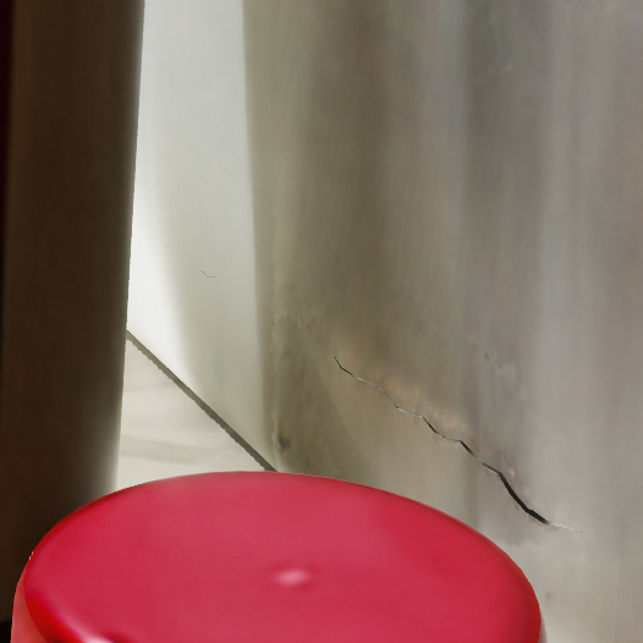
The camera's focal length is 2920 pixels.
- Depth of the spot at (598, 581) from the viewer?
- 13.1 in
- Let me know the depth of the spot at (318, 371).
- 14.9 in
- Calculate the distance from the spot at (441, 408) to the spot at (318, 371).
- 1.3 in
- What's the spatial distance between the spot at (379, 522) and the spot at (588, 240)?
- 1.5 in
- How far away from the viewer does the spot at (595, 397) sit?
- 12.7 in
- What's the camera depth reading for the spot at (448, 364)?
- 13.6 in
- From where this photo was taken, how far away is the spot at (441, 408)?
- 13.8 in
